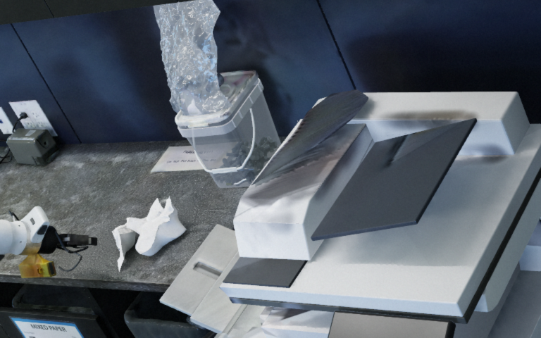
In camera coordinates, the grey box at 38,146 has a depth of 3.96 meters.
Comparing point 244,56 and point 473,161, the more distant object is point 244,56.
The depth of the clear plastic bag at 193,98 is 3.29 meters.
Depth-wise, of point 2,108 and the clear plastic bucket at 250,138, the nearer is the clear plastic bucket at 250,138.
